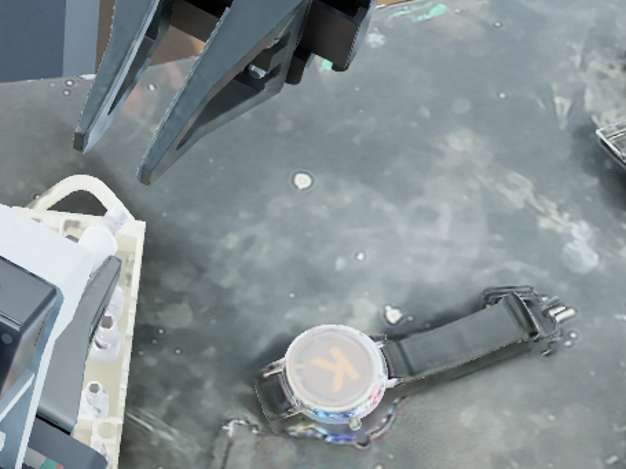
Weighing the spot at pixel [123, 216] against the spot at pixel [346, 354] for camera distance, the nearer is the spot at pixel [123, 216].
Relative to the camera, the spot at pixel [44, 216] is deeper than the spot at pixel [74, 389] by 239 mm.
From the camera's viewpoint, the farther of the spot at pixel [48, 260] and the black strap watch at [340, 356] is the black strap watch at [340, 356].
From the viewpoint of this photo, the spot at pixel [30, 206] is 922 mm away.
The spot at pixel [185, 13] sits 795 mm from the camera.
